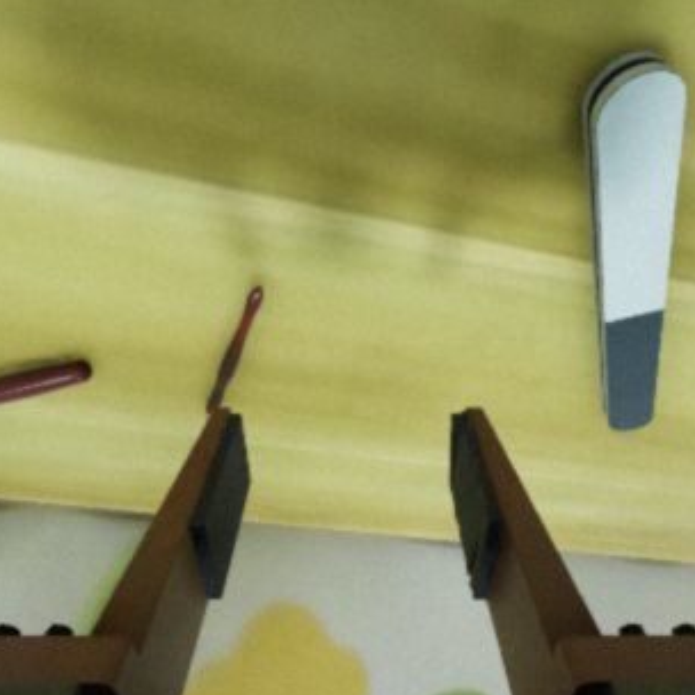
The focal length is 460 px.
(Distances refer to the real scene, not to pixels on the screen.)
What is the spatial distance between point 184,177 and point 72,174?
0.111 feet

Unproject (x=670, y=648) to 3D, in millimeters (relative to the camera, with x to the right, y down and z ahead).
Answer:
(46, 42, 65)

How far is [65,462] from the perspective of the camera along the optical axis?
0.31 metres

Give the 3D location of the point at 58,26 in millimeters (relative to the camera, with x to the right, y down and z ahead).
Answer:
(-68, -76, 109)

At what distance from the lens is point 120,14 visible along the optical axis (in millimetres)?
106

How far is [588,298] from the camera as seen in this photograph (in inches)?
6.89

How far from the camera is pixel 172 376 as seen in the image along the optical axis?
0.732ft

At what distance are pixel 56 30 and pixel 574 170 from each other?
0.459 feet

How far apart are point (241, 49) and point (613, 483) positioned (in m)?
0.33

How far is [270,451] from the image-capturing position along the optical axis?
0.937 feet

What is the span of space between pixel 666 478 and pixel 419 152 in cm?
29.5

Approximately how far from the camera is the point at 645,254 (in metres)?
0.14

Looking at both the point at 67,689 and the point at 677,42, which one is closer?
the point at 67,689

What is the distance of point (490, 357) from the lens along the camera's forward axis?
20.6 cm

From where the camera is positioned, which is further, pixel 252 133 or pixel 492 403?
pixel 492 403

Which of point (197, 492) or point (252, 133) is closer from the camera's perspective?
point (197, 492)

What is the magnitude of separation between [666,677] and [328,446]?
0.735 feet

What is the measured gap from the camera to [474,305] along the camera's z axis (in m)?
0.18

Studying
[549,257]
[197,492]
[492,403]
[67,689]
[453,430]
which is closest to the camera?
[67,689]

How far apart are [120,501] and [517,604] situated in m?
0.35

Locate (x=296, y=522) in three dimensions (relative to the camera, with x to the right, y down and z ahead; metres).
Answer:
(-0.043, 0.147, 0.391)

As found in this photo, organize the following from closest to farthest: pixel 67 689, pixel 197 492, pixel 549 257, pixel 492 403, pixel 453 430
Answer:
pixel 67 689 → pixel 197 492 → pixel 453 430 → pixel 549 257 → pixel 492 403

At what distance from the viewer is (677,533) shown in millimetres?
394
